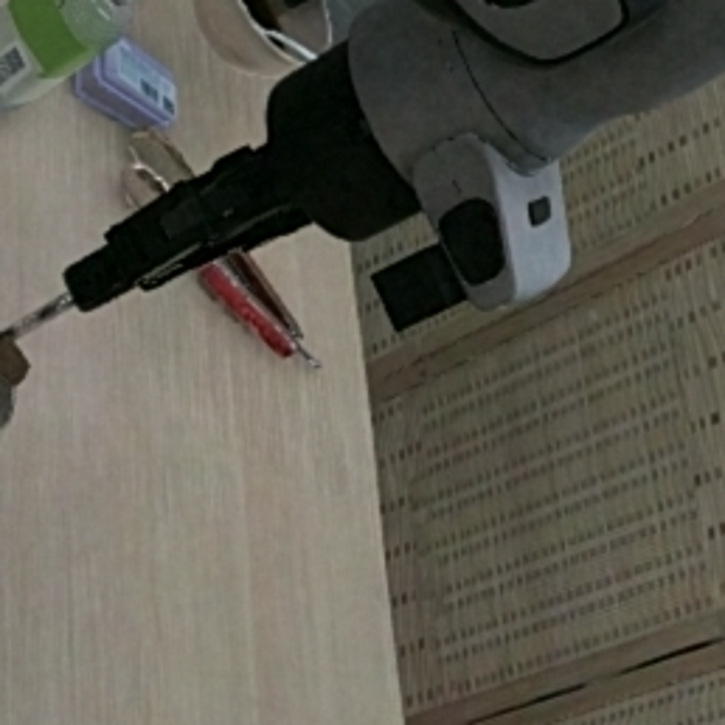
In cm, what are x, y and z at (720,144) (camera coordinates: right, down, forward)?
(40.3, -24.3, 201.8)

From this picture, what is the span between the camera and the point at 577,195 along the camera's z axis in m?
2.124

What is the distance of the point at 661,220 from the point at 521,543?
40.5 centimetres

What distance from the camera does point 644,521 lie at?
1.861 meters

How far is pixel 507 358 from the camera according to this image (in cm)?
208.9

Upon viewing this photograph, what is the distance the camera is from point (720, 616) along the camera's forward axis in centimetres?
174.5

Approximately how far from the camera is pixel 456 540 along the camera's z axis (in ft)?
6.602

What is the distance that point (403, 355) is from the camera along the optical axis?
2.198 meters

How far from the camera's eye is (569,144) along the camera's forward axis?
2.200ft

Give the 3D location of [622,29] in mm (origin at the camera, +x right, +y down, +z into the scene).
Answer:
(86, -110, 596)

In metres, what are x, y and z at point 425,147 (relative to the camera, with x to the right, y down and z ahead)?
(0.023, -0.080, 0.664)

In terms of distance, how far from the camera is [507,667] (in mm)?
1881

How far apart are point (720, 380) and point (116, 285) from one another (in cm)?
123.8

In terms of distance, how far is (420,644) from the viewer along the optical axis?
1.972 metres
